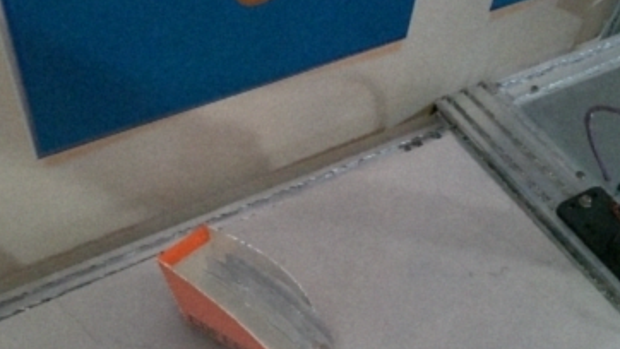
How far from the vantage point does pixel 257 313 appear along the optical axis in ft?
2.131

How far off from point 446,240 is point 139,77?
0.372 metres

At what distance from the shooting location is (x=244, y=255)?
2.203ft

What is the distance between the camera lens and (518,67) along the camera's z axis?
1.033 meters

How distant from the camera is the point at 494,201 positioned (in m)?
0.870

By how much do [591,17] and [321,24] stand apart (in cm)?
47.5

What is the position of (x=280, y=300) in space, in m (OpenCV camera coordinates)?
(-0.027, 0.113, 0.669)

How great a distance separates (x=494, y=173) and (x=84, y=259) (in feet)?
1.600

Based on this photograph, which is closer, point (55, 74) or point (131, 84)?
point (55, 74)

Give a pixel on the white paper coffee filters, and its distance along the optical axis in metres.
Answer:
[256, 272], 0.664 metres

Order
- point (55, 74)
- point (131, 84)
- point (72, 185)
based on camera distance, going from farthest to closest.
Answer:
1. point (72, 185)
2. point (131, 84)
3. point (55, 74)

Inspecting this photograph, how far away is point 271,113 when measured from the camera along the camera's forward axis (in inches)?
32.43

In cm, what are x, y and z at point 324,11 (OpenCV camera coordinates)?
(1.5, -16.3, 75.5)

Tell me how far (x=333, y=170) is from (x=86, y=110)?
13.43 inches

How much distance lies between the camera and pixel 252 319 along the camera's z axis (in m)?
0.647

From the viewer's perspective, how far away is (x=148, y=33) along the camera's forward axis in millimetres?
659

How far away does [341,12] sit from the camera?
770mm

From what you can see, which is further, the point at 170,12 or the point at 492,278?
the point at 492,278
